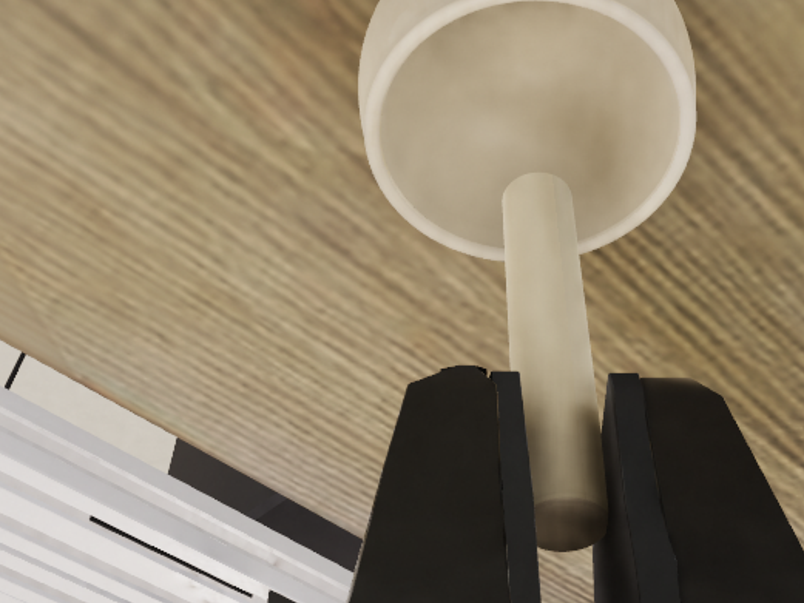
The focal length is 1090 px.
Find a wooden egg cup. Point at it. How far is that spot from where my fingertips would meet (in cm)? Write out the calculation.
Where the fingertips would meet: at (555, 432), depth ≈ 11.4 cm
Wooden egg cup: at (496, 82), depth ≈ 17.8 cm
Forward = object depth - fingertip depth = 17.8 - 11.4 = 6.4 cm
Right of the fingertips ≈ -0.4 cm
Down from the fingertips ≈ -4.9 cm
Straight-line distance = √(forward² + right² + down²) = √(6.4² + (-0.4)² + (-4.9)²) = 8.1 cm
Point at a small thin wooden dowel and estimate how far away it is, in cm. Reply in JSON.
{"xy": [547, 346], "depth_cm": 11.5}
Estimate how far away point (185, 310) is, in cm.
25.3
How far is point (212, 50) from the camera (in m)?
0.207
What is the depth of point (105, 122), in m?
0.218
